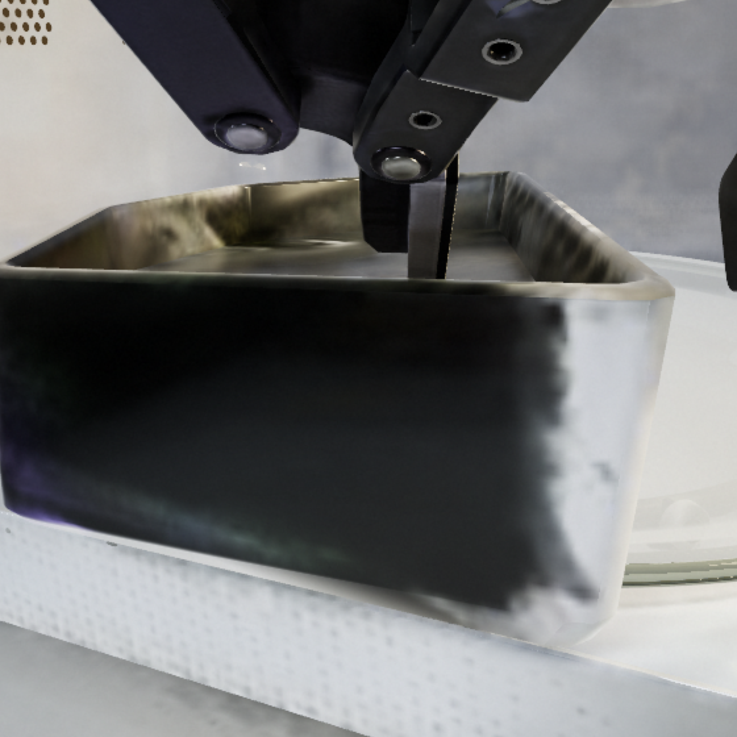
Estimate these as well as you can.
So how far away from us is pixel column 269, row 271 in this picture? Approximately 221 mm.
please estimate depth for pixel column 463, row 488 Approximately 129 mm.
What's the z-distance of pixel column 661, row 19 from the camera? Approximately 372 mm.
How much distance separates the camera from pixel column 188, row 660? Approximately 198 mm.
